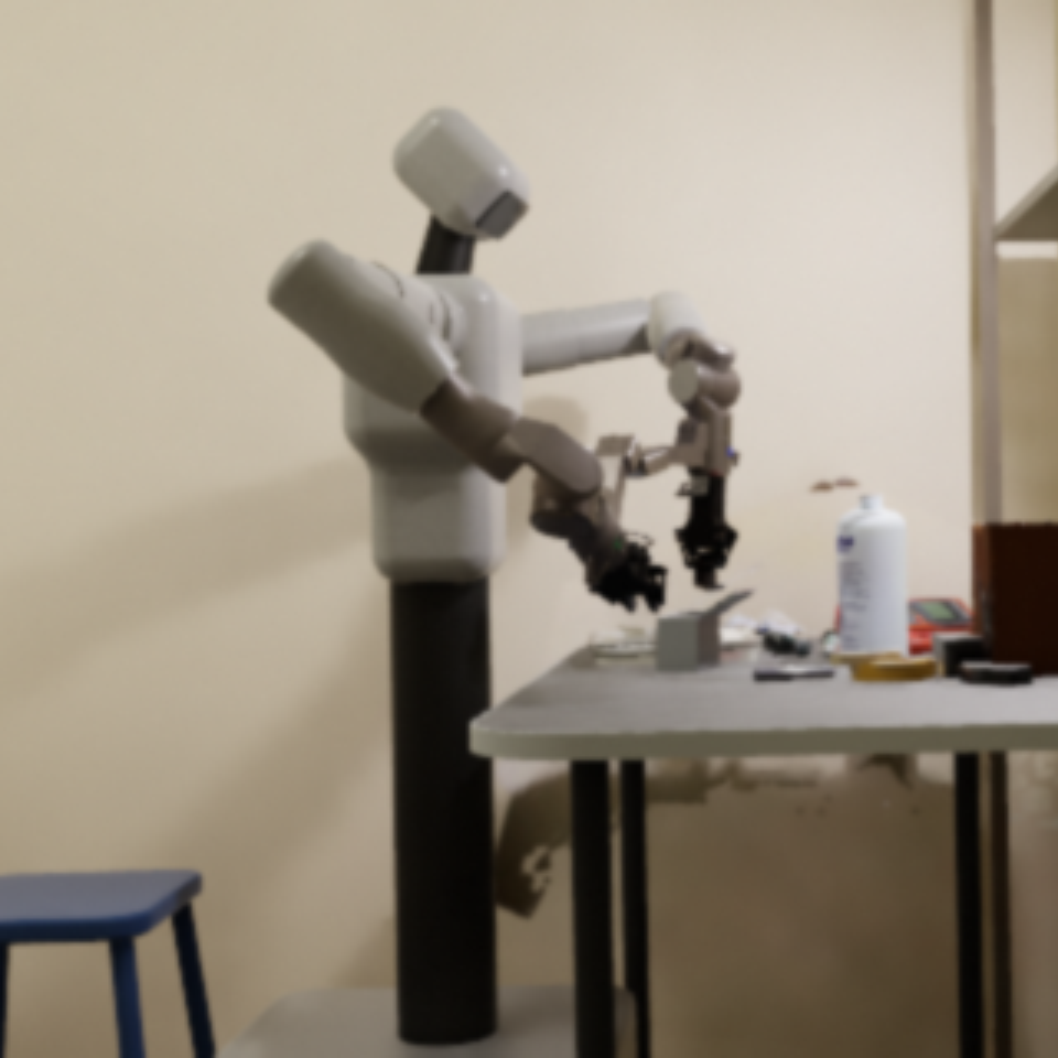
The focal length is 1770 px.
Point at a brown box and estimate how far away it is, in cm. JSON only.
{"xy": [1019, 567], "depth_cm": 201.3}
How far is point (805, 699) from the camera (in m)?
1.837
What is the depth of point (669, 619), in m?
2.174
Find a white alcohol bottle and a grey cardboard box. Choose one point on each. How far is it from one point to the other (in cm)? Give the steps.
White alcohol bottle: at (857, 537), depth ~ 220.1 cm
Grey cardboard box: at (686, 649), depth ~ 216.8 cm
Difference across the image ~ 25.3 cm
Depth difference = 220.1 - 216.8 = 3.3 cm
Distance = sqrt(difference across the image**2 + depth difference**2) = sqrt(25.3**2 + 3.3**2) = 25.5 cm
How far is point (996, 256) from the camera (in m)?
2.825
